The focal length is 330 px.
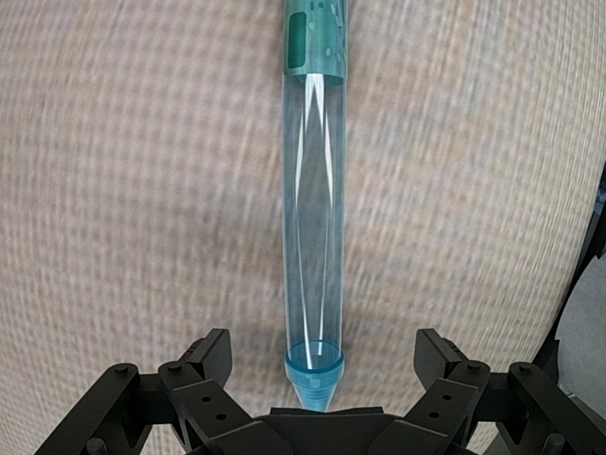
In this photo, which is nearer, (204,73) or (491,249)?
(204,73)

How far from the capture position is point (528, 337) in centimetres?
20.1

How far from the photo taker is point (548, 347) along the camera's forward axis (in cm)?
19.8

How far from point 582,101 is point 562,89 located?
0.025 meters

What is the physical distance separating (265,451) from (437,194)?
0.154 m

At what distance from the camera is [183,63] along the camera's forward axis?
0.142m

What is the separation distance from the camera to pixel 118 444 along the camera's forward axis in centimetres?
6.8

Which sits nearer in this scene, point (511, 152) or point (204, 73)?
point (204, 73)

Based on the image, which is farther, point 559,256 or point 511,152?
point 559,256

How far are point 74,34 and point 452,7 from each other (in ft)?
0.692

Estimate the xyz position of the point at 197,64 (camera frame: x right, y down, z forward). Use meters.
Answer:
(-0.053, -0.080, 0.142)

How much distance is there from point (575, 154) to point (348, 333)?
20.1 centimetres

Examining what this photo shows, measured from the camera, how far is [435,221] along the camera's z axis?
0.562 ft

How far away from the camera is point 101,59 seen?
5.34 inches

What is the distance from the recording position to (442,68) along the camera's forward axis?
0.152 meters

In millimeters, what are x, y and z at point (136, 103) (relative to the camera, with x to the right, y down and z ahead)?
(-85, -63, 144)

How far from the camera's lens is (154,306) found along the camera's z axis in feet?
0.553

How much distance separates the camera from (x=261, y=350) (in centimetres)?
18.0

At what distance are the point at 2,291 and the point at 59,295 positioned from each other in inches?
2.28

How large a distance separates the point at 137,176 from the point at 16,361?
0.613 ft

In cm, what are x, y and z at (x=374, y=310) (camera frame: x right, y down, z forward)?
(4.1, 4.8, 18.1)
